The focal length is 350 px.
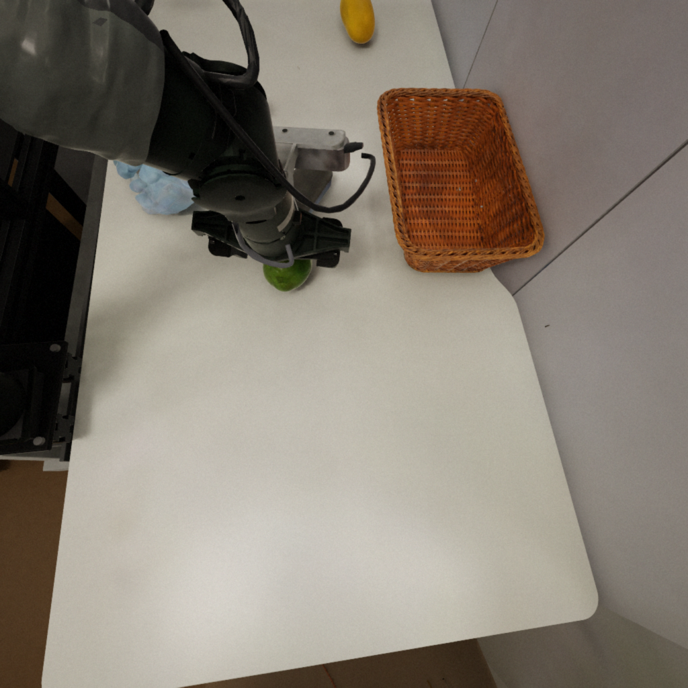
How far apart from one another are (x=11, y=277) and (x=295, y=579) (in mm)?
535

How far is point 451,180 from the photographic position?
0.567 meters

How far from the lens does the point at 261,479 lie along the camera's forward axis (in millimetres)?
423

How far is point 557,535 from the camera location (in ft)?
1.393

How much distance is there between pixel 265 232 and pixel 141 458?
31.8 cm

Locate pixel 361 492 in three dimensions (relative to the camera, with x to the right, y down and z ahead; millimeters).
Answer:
(21, 180, 426)

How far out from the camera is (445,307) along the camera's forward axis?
0.512 m

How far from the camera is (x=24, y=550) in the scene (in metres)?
1.015

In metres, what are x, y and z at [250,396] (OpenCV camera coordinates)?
(-0.120, 0.068, 0.453)

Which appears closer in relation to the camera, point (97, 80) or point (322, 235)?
point (97, 80)

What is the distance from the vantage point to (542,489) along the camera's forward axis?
1.445 feet

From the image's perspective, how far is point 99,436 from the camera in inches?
16.79

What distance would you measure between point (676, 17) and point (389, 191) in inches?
11.07

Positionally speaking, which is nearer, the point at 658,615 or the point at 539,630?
the point at 658,615

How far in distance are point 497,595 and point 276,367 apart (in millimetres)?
373

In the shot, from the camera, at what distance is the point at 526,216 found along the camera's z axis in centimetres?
47.1

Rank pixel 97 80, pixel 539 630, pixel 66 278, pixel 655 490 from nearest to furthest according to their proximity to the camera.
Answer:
pixel 97 80
pixel 655 490
pixel 539 630
pixel 66 278

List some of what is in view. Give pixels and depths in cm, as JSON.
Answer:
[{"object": "brown woven basket", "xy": [437, 222], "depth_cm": 53.9}, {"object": "yellow mango", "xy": [363, 19], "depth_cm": 63.3}]
